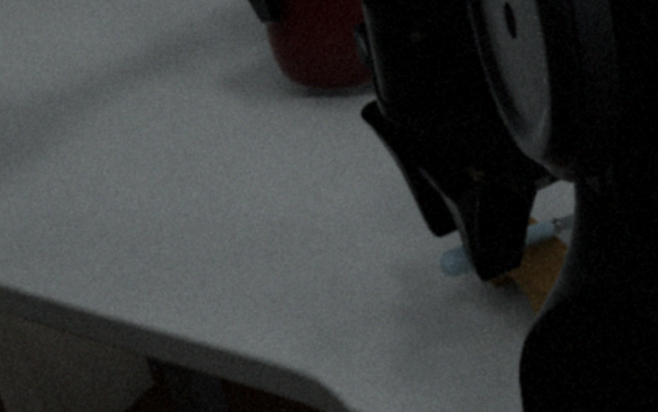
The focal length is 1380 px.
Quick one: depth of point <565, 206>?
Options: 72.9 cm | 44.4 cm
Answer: 72.9 cm
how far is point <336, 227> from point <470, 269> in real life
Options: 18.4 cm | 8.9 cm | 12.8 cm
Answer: 12.8 cm
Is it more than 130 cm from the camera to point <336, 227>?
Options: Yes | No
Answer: No
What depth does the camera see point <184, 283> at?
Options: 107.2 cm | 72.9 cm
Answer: 72.9 cm
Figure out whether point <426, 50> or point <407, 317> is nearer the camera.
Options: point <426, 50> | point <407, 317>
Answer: point <426, 50>
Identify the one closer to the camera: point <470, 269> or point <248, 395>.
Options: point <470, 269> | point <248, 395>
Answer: point <470, 269>
